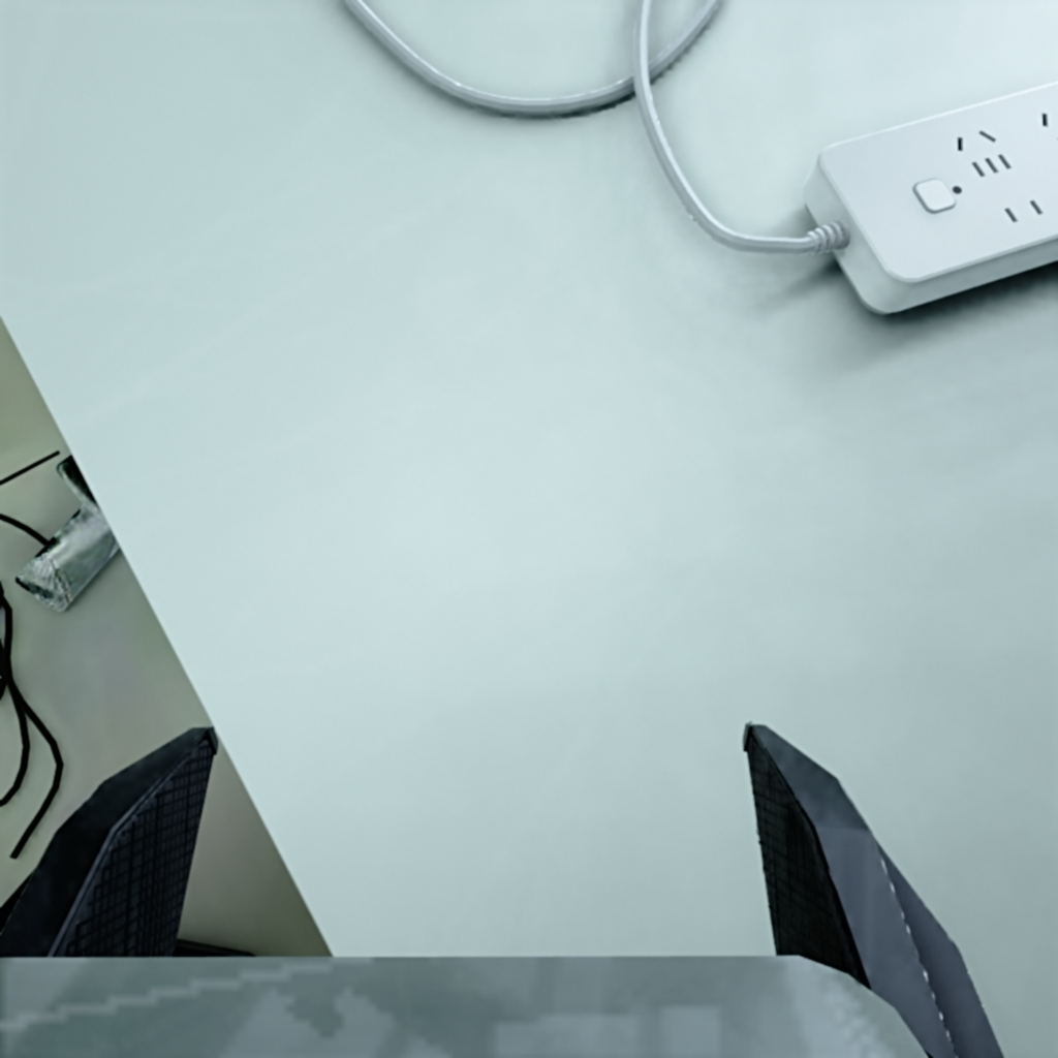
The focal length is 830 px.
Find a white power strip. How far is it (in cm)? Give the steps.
Position in the image: (941, 172)
Edges: (919, 120), (966, 289)
Apparent span = sqrt((966 - 919)**2 + (289 - 120)**2) = 175 px
Physical span ~ 7.1 cm
Distance = focal length * physical span / apparent span = 830 * 7.1 / 175 = 33.7 cm
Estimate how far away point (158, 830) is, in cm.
11.3
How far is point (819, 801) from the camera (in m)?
0.107
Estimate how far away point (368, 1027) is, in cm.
2.3
